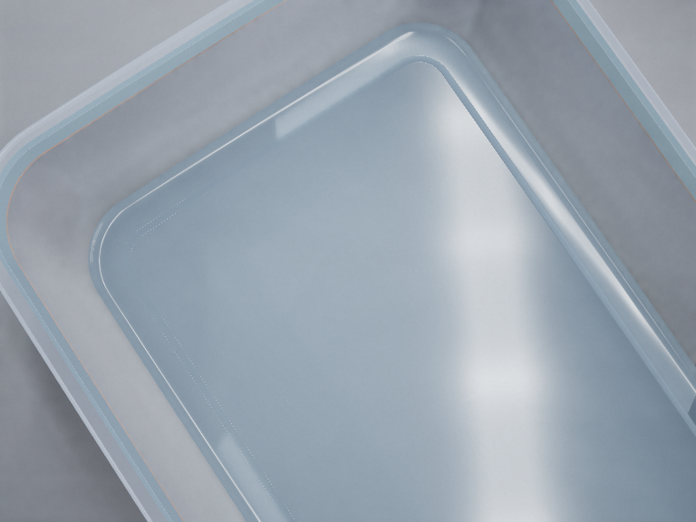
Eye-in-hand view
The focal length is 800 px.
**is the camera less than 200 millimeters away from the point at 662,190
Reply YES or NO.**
YES

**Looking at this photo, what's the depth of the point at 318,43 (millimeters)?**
186 millimeters

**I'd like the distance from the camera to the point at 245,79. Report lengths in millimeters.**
179 millimeters

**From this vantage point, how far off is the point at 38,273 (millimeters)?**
156 millimeters

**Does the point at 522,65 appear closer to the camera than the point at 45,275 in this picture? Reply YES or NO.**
NO

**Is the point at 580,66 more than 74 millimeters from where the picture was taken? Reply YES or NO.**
YES

